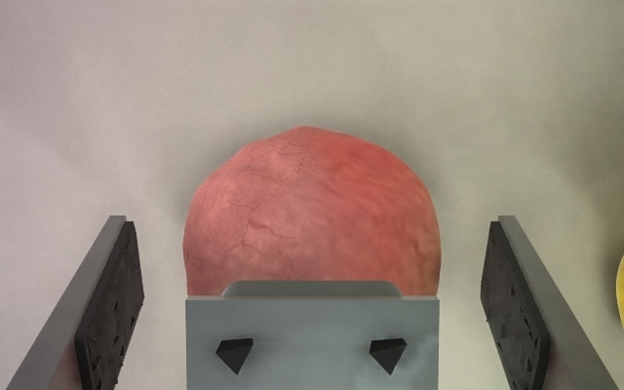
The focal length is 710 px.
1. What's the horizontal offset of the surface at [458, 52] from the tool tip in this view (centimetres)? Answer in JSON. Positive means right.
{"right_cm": 4.3}
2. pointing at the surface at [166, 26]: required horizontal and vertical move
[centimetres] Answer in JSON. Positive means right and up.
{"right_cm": -4.2, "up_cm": 4.4}
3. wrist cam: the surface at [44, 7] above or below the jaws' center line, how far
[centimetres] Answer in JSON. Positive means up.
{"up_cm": 4.9}
